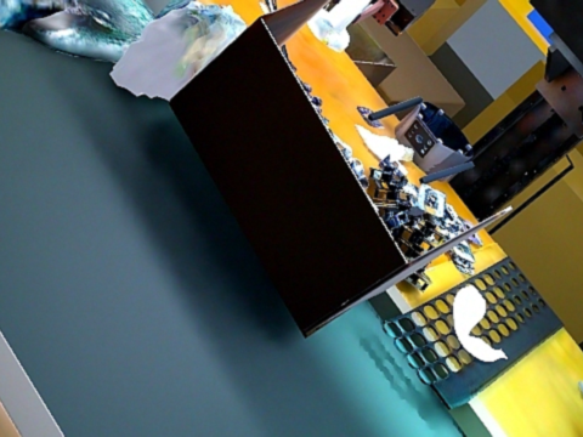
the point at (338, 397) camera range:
34.7 inches.
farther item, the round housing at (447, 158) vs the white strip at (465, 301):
The round housing.
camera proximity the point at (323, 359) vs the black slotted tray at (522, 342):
The point at (323, 359).
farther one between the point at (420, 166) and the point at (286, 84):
The point at (420, 166).
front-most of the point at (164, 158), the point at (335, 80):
The point at (164, 158).
